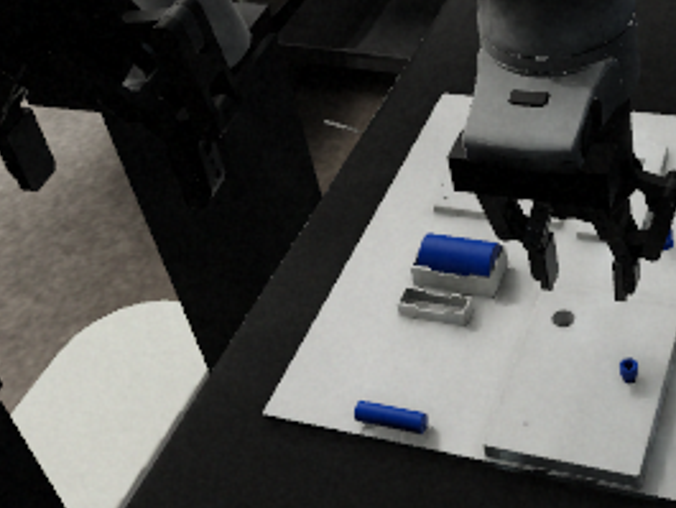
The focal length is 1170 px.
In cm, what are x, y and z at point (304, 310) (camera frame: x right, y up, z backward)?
(-2.5, -4.3, -93.1)

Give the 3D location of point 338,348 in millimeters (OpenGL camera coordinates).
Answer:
(1, -70, -886)

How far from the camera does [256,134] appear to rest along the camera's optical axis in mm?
1232

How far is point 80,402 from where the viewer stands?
5.336ft

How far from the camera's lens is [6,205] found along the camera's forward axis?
2.480m

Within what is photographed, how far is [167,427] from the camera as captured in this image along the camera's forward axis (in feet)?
5.121

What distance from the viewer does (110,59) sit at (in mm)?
502

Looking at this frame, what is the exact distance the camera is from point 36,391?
1658 millimetres

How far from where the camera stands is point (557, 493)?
76.2 centimetres

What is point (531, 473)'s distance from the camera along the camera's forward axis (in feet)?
2.539

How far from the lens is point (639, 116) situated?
3.306 feet

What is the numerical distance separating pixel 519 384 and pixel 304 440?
0.511ft

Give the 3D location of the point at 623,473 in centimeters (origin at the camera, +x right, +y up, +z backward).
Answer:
(18.1, -13.8, -73.8)
